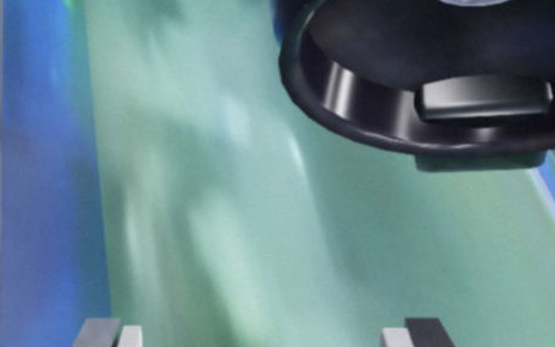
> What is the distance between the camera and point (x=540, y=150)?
About 177 millimeters.
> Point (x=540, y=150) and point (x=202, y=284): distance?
About 193 millimeters.
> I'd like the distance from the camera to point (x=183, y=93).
About 422 millimeters.
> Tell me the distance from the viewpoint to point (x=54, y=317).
About 279 millimeters.
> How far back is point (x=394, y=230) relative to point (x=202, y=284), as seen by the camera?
About 127 millimeters.
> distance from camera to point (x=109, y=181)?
About 347 millimeters.
